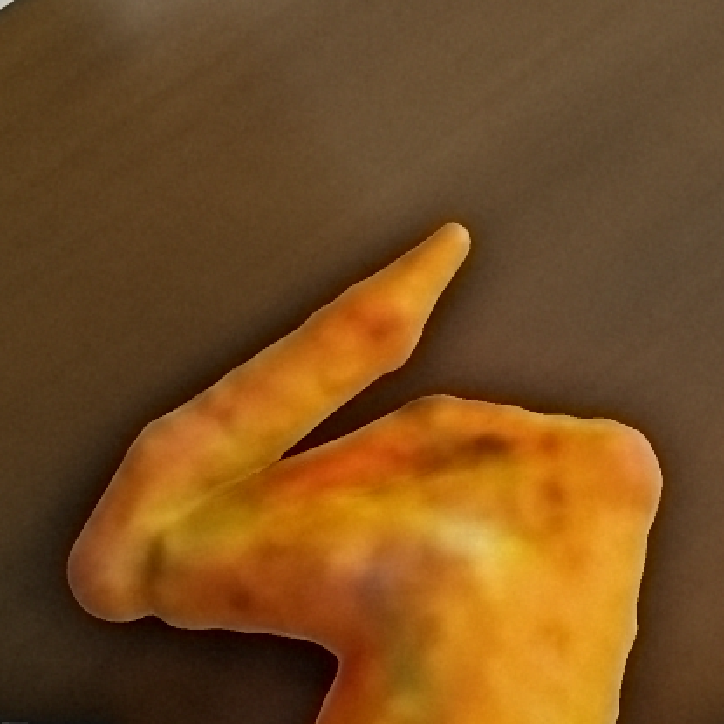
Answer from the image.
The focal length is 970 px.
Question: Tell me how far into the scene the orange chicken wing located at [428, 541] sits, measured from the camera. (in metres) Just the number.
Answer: 0.085

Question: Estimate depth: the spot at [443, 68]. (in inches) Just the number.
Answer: 4.2

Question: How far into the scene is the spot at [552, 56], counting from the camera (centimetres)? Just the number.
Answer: 10.6

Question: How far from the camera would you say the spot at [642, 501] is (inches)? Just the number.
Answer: 3.5

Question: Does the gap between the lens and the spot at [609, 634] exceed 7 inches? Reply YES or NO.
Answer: NO

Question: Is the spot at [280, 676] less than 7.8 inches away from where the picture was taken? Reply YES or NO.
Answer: YES

